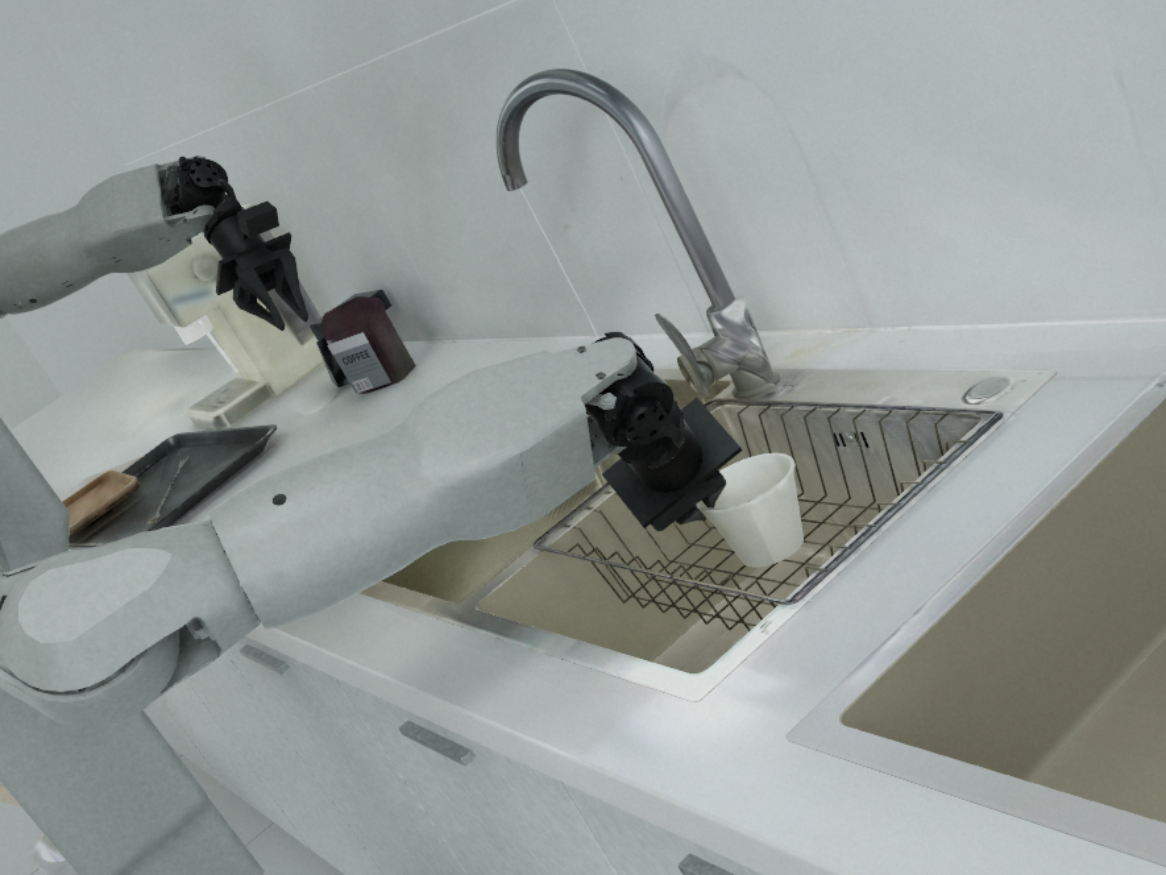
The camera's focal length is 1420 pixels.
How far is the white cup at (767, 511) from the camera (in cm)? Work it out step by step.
True size ≈ 10.1 cm
Endpoints: (730, 465), (798, 548)
Size in the image = √((798 − 730)² + (548 − 465)²) = 107 px
Depth = focal length × true size ÷ size in the image = 1420 × 10.1 ÷ 107 = 134.0 cm
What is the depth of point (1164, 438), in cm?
103.3
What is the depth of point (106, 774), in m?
1.49
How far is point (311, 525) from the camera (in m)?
0.99
